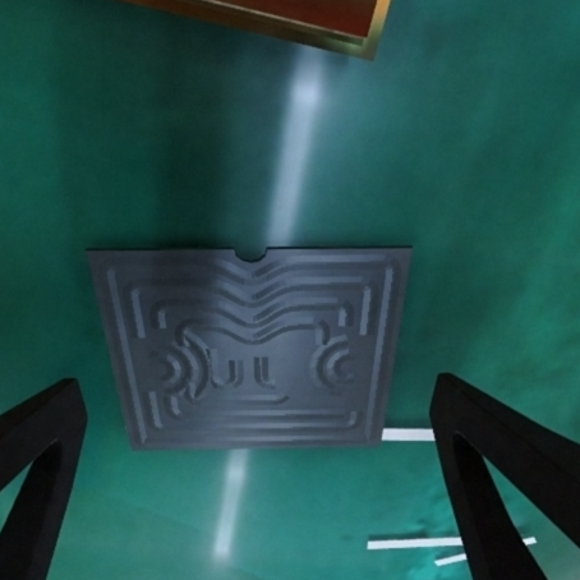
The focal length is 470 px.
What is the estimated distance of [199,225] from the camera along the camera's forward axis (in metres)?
0.113

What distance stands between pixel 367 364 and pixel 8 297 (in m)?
0.098

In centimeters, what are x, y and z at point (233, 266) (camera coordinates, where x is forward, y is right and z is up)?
(11.6, -1.4, 0.6)

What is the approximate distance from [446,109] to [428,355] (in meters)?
0.067

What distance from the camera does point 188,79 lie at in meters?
0.097

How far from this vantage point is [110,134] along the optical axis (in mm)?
102

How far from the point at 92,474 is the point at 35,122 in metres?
0.114

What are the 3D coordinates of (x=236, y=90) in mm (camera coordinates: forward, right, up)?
(99, -11, 42)

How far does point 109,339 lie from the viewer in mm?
125

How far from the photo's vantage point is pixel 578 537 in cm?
6.7

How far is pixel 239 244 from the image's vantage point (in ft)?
0.381

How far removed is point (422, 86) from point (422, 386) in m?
0.084

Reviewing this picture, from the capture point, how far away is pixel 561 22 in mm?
96

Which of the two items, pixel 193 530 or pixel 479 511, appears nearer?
pixel 479 511

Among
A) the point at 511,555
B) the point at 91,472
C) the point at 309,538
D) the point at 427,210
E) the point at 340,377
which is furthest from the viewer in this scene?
the point at 309,538

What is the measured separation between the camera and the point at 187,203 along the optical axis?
11.0 cm

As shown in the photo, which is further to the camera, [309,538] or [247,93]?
[309,538]
